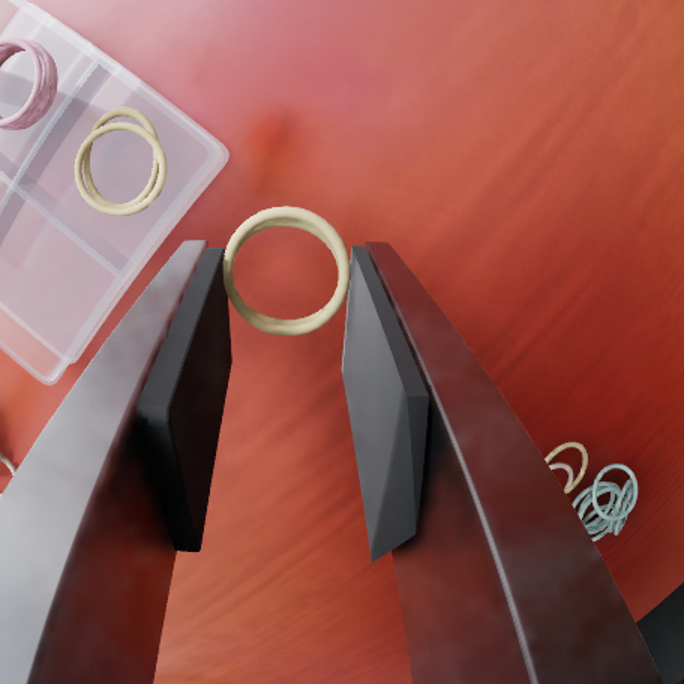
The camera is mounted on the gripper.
What up/down adjustment of the end effector, in its own frame, centers it on the pink hair tie located at (33, 93) (m)? Roughly is fine. Number only. Positive means down.

-0.04

Given the wrist camera frame, should the end effector be moved up or down to point directly at the pale yellow ring located at (164, 158)?

up

What advance is still needed to bring the fingertips level with the pink hair tie located at (33, 93) (m)? Roughly is fine. Number only.

0.02

How far ahead along the tool axis is the pale yellow ring located at (164, 158) from the TCP (m)? Roughly is fine. Number only.

0.02

Sideways adjustment for the pink hair tie located at (33, 93) (m)? Roughly is fine. Number only. Count right as positive.

-0.05

Does the pale yellow ring located at (164, 158) appear on the left or right relative to the tool tip?

left

